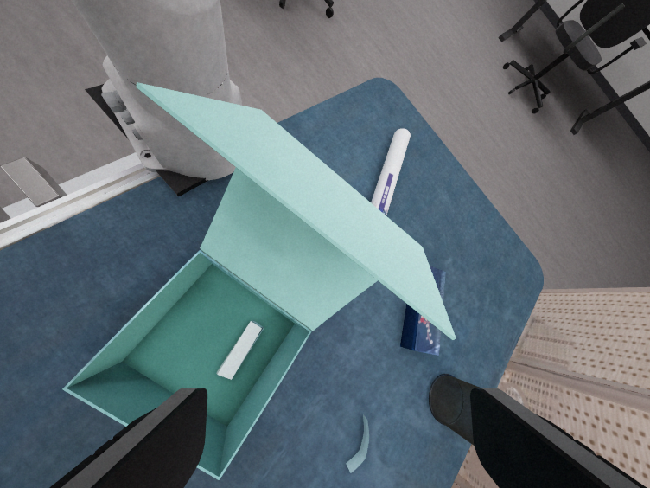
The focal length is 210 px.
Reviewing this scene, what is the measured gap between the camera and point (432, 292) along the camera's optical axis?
0.115 m

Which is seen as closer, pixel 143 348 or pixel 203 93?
pixel 203 93

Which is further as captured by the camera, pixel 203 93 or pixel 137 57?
pixel 203 93

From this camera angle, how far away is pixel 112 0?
0.144 metres

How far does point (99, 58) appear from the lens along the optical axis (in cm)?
104.4

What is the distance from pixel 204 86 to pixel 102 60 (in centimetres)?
148.0

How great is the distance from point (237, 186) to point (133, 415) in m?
0.242

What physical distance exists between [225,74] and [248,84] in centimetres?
133.6

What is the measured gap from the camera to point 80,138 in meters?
0.945

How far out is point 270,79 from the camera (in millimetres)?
1326

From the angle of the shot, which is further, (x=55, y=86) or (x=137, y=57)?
(x=55, y=86)

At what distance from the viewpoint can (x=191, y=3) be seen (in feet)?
0.528

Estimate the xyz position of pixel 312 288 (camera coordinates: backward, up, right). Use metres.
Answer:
(-0.226, -0.048, -0.012)

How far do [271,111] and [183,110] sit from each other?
143.8 centimetres

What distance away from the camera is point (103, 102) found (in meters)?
0.318

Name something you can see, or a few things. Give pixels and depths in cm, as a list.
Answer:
- product box [291, 249]: 20.8 cm
- paper strip [356, 459]: 31.7 cm

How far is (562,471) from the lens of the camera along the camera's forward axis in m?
0.041

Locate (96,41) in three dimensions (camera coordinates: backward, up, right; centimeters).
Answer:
(-105.7, 101.8, -114.1)
